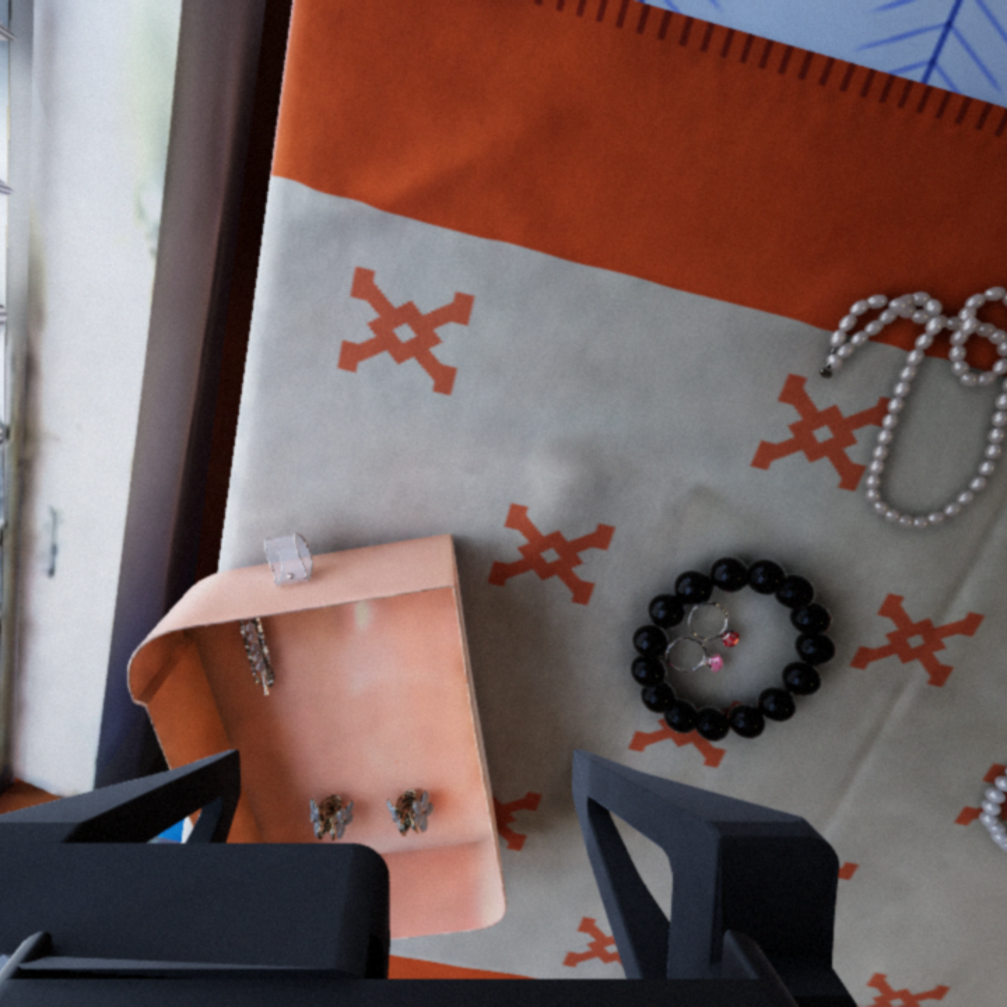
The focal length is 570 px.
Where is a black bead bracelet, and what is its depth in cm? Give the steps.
Pixel: (797, 589)
Endpoints: (640, 698), (816, 602)
Size in the image = √((816 - 640)² + (698 - 602)²) = 200 px
Physical size ≈ 8.7 cm
Depth = focal length · physical size / size in the image = 570 · 8.7 / 200 = 24.8 cm
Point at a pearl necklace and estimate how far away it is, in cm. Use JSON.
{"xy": [929, 316], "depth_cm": 21.7}
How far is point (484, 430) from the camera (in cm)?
23.9
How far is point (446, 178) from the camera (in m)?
0.210
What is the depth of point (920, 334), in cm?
22.1
